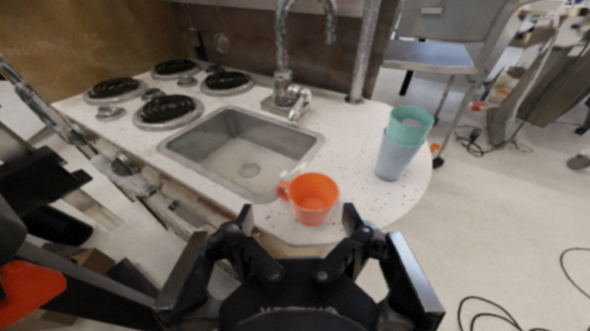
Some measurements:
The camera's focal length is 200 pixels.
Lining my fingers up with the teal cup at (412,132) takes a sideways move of one hundred twenty-four millimetres right.
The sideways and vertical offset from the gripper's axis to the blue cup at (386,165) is one hundred seventeen millimetres right and sixteen millimetres up.
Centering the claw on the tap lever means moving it six millimetres right and ninety-one millimetres up.
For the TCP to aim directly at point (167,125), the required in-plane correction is two hundred forty-one millimetres left and forty-five millimetres up.
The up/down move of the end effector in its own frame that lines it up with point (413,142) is fifty-three millimetres up.
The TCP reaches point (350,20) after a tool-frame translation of one hundred millimetres right, two hundred twenty-four millimetres up and three hundred three millimetres forward.
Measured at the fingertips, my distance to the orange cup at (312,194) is sixty-two millimetres.
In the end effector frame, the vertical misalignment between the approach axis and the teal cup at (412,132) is sixty-four millimetres up.
